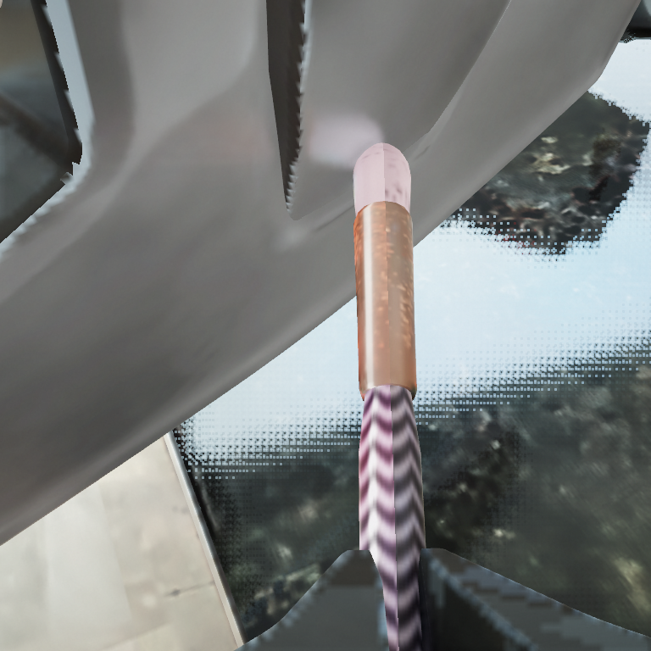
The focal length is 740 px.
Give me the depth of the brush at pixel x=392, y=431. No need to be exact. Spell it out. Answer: nine centimetres
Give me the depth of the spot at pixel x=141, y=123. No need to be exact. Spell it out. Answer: eight centimetres
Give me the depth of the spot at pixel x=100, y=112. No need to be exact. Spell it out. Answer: eight centimetres
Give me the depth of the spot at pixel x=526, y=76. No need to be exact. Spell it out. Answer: sixteen centimetres
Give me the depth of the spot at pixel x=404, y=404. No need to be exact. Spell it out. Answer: nine centimetres
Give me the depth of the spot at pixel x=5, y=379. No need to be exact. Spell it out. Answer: ten centimetres
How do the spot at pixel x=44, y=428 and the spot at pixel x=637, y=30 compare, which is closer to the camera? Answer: the spot at pixel x=44, y=428
